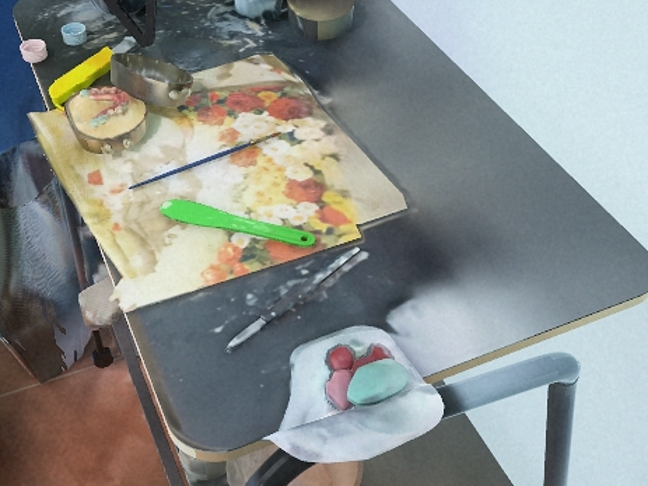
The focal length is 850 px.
### the depth at the white plastic bag at (317, 434)?
A: 16 cm B: 33 cm C: 66 cm
C

### Quick one: depth of the floral printed sheet at (224, 115)?
A: 247 cm B: 158 cm C: 101 cm D: 386 cm
C

### Range to the beige plaster dental mold at (107, 130)?
A: 94 cm B: 685 cm C: 182 cm D: 353 cm
A

